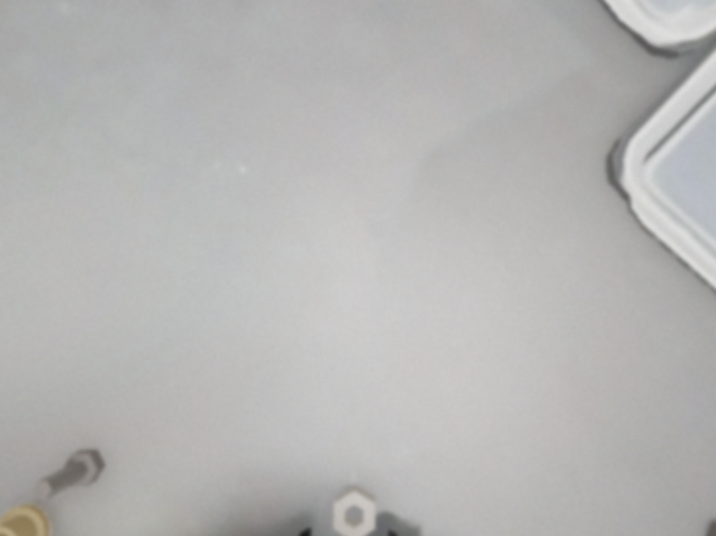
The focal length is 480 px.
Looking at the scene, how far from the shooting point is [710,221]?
14.0 centimetres

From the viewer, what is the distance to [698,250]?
0.137m

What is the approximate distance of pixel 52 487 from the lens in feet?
0.415

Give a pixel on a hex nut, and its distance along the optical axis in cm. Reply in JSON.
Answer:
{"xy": [355, 497], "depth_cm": 13.6}

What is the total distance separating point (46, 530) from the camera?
0.140 meters

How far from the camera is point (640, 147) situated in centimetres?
14.0

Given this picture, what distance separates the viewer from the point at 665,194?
14.1 centimetres

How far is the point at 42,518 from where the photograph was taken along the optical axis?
14.1 centimetres

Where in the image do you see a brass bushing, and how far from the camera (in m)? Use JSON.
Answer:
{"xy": [25, 524], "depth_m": 0.138}
